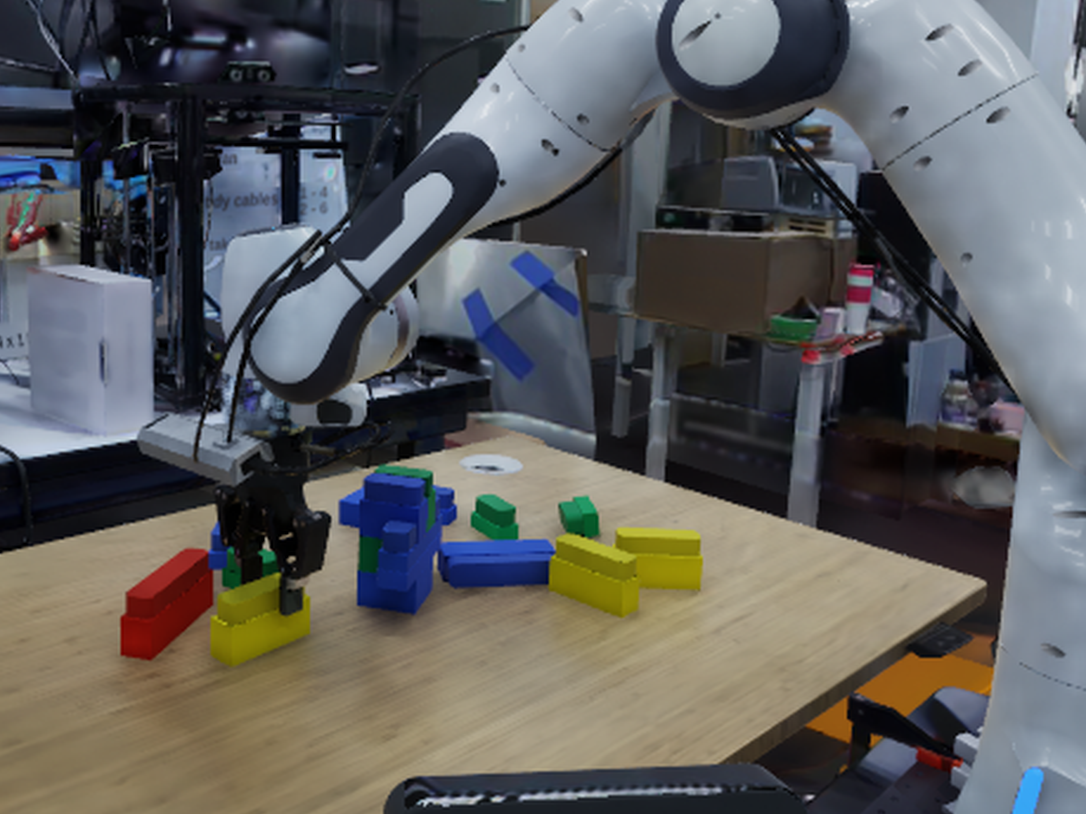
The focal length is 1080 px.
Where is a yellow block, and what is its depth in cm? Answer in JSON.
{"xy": [261, 621], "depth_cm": 99.2}
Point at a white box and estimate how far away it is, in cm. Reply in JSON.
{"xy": [114, 382], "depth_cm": 144.4}
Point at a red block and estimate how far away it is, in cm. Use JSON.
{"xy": [176, 580], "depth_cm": 101.7}
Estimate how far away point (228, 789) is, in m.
0.793
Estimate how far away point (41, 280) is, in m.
1.522
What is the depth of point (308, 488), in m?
1.470
